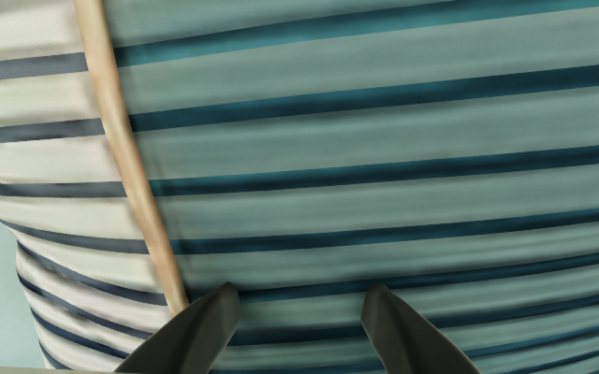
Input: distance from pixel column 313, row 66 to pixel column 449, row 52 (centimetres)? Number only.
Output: 4.4
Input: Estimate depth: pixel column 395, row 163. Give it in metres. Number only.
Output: 0.143
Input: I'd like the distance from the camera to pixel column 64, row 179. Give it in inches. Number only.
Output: 6.8
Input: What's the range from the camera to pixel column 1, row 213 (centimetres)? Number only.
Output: 21.3
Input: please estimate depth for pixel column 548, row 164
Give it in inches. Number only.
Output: 5.5
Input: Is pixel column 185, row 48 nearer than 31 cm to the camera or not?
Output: Yes
